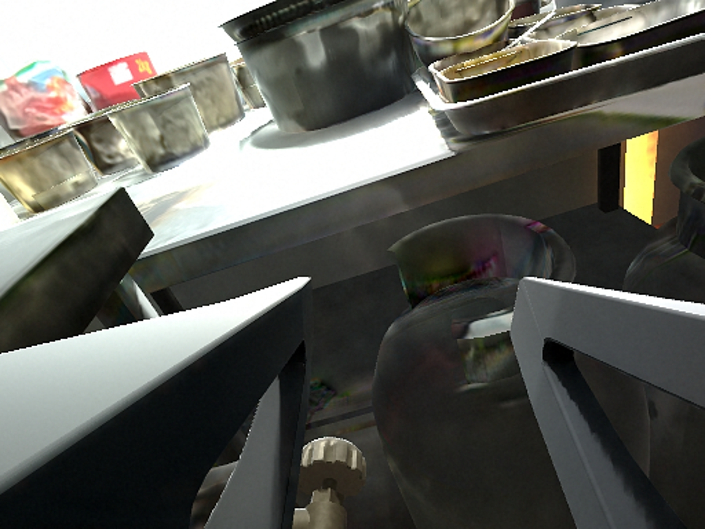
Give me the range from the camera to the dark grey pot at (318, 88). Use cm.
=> about 52.5 cm
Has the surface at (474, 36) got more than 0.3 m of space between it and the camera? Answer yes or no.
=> yes
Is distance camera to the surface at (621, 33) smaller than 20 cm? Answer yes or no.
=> no
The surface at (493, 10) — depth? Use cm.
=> about 54.4 cm
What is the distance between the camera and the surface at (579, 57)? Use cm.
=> about 34.5 cm
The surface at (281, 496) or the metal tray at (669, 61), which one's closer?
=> the surface at (281, 496)
